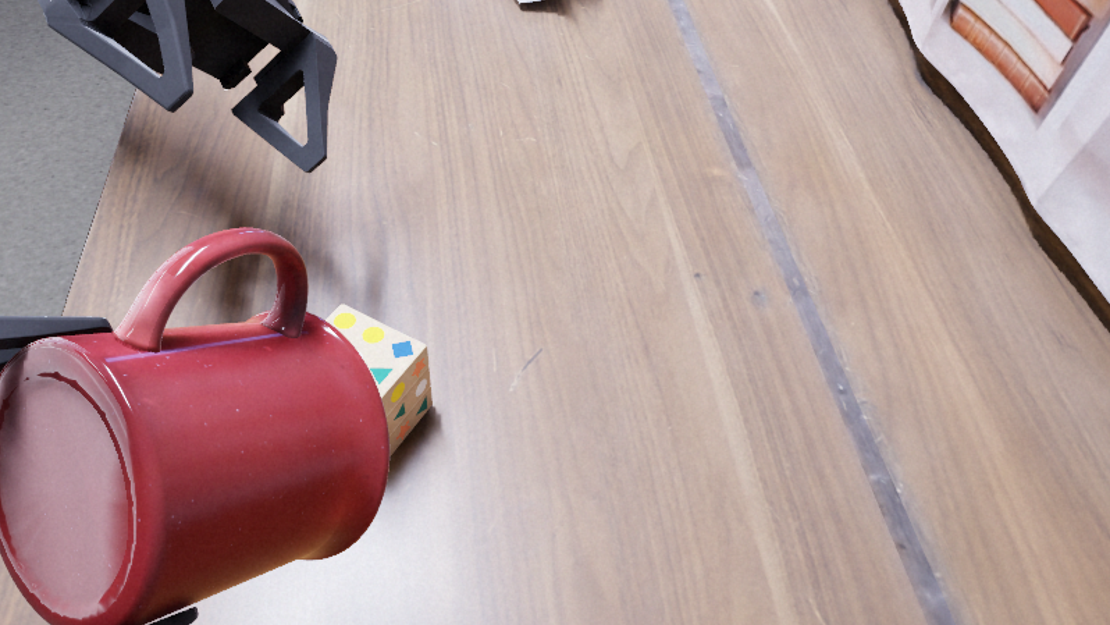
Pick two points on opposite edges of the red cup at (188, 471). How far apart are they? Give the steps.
Actual size ≈ 8.2 cm
Endpoints: (129, 309), (231, 587)
Apparent size = √((231 - 129)² + (587 - 309)²) = 296 px
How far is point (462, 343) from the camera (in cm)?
51.7
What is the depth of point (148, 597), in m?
0.21
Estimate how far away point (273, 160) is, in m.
0.60
